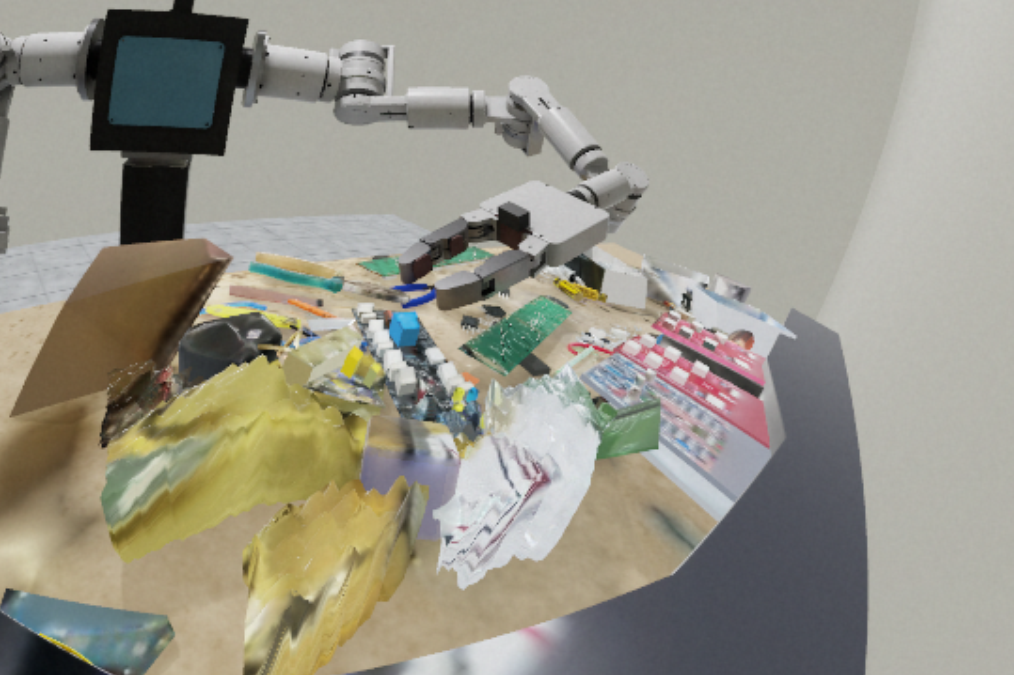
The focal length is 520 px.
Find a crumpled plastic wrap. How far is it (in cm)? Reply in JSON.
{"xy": [499, 510], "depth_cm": 24.4}
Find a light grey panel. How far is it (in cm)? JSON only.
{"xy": [678, 470], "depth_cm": 39.7}
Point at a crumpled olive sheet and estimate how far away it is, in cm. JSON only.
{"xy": [371, 536], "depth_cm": 20.3}
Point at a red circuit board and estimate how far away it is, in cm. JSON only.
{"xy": [736, 414], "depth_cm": 51.4}
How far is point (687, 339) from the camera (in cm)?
65.5
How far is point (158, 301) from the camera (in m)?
0.368
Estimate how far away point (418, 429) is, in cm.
28.3
